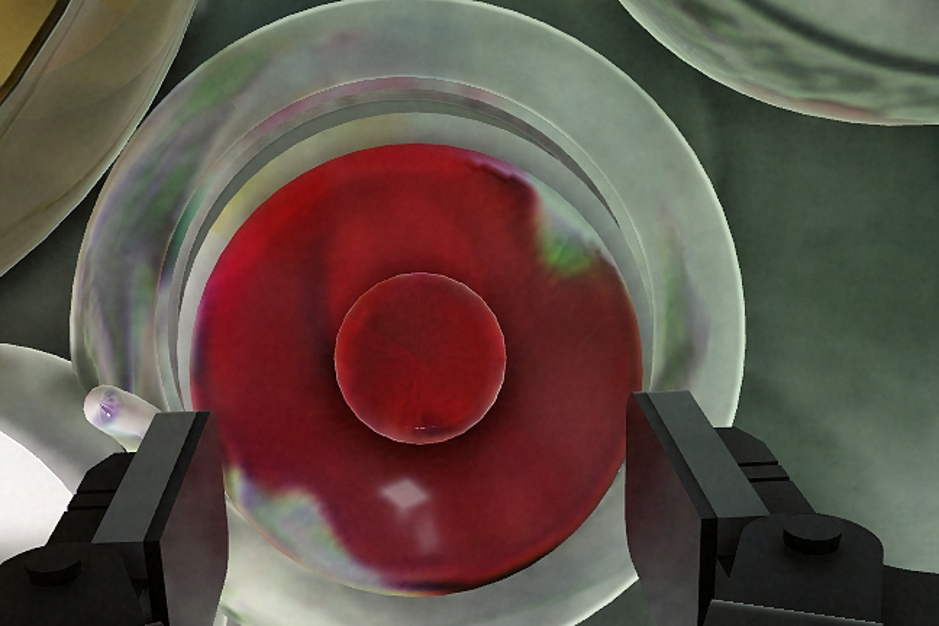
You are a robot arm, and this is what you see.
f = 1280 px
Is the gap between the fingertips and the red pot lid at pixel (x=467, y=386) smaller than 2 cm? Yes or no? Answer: no
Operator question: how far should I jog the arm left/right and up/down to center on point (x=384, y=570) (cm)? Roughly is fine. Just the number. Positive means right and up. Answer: -1, -4
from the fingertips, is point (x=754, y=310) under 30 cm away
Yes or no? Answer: yes
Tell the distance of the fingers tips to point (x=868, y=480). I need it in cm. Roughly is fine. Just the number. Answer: 18
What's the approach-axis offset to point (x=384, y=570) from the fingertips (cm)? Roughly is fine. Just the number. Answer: 5
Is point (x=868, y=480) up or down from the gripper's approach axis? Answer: down
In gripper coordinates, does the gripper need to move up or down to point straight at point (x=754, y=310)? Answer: down
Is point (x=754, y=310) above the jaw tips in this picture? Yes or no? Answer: yes
